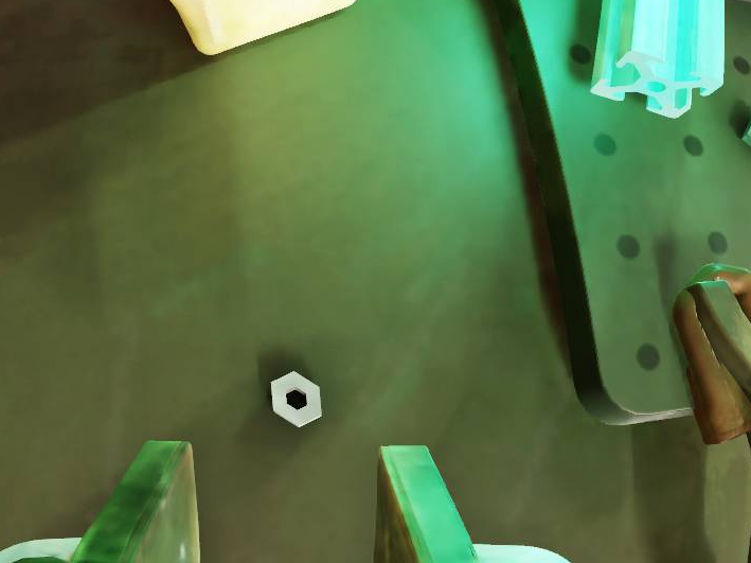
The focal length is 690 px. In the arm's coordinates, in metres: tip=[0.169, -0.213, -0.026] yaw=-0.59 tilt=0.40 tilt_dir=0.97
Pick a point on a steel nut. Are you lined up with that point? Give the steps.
Steel nut: at (293, 416)
Spot straight below the gripper: (291, 490)
Gap right in the image ≈ 0.000 m
Gap up in the image ≈ 0.016 m
Image right, in the arm's axes = (cos(yaw), sin(yaw)) = (cos(-0.59), sin(-0.59)) = (0.831, -0.556)
Image up, in the arm's axes = (-sin(yaw), cos(yaw)) = (0.556, 0.831)
Move = gap right × image right + gap up × image up = 0.000 × (0.831, -0.556) + 0.016 × (0.556, 0.831) = (0.009, 0.013) m
New position = tip + move = (0.169, -0.213) + (0.009, 0.013) = (0.178, -0.200) m
Distance to move = √(0.009² + 0.013²) = 0.016 m
Lined up (within 0.02 m)? 0.016 < 0.02, so yes
